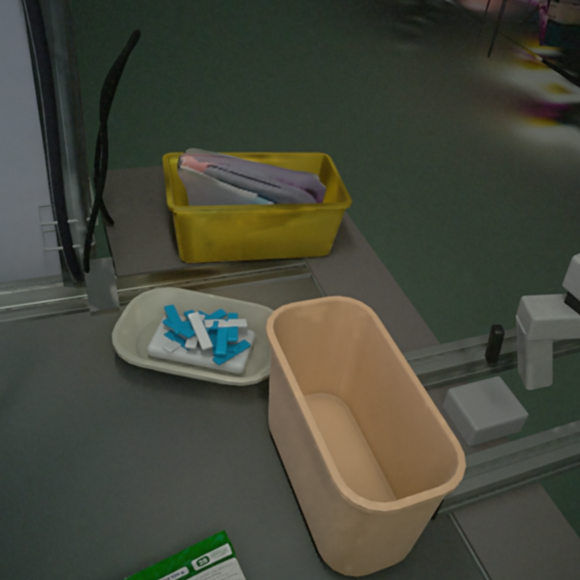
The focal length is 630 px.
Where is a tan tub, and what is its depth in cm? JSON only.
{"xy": [337, 360], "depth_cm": 56.4}
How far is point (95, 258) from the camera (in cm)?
66.4
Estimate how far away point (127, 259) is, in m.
0.701
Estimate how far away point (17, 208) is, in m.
0.611
